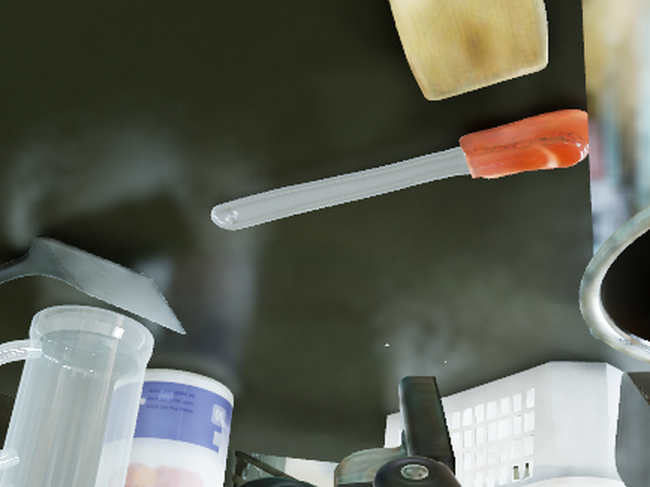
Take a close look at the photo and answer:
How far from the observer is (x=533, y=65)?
0.386 metres

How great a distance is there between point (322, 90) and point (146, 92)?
8.9 cm

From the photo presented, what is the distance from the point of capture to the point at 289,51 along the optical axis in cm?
40.1

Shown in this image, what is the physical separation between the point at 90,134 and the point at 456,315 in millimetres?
290

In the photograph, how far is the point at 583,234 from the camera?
0.510m

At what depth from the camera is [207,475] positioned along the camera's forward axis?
28.10 inches

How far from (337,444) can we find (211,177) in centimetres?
48.7

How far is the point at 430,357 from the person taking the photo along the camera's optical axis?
68.4 cm

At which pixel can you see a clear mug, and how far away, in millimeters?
(60, 457), 585 millimeters

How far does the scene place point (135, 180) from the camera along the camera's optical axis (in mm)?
501

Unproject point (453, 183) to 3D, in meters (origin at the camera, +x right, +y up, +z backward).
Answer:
(0.074, 0.033, -0.477)

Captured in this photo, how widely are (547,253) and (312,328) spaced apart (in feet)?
0.671

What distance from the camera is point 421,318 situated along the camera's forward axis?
2.048 ft

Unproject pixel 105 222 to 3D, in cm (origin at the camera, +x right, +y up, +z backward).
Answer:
(-13.7, 1.2, -54.3)

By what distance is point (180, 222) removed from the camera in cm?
53.6

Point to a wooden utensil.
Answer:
[468,38]
